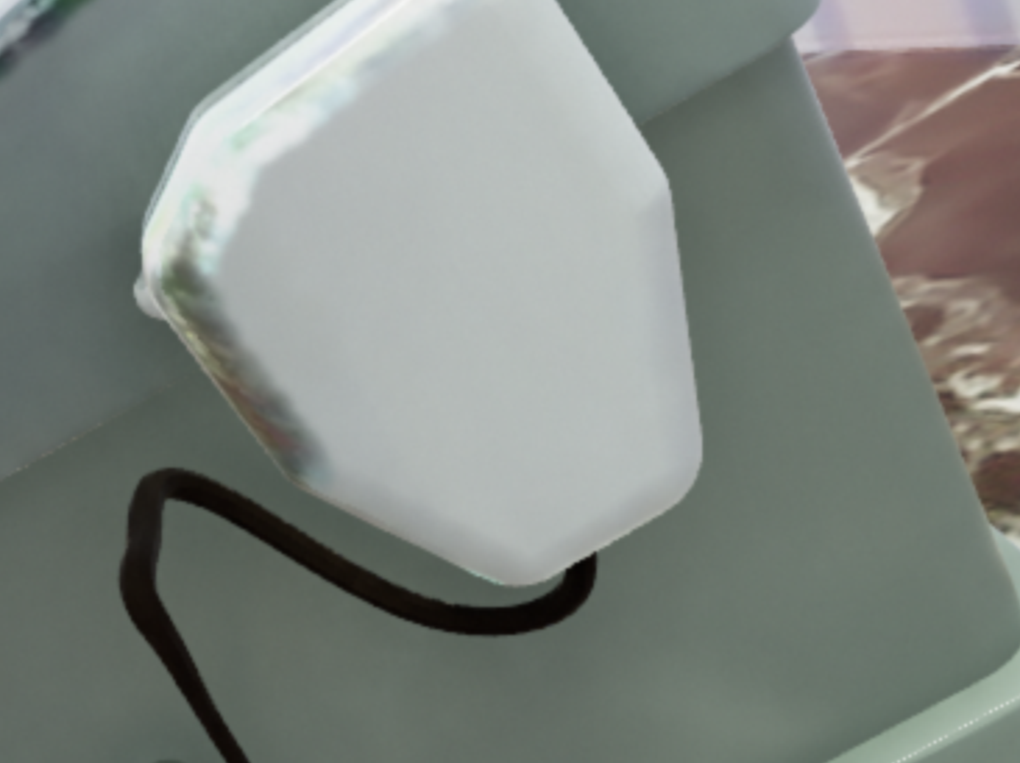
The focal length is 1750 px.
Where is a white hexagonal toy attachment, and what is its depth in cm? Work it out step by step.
Location: (494, 246)
Endpoints: (290, 33), (699, 463)
Apparent size = sqrt((699 - 290)^2 + (463 - 33)^2) = 593 px
Actual size: about 5.5 cm
Depth = focal length * actual size / apparent size = 1750 * 5.5 / 593 = 16.2 cm
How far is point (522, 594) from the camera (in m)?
0.212
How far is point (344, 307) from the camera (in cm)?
15.6
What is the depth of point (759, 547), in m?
0.215
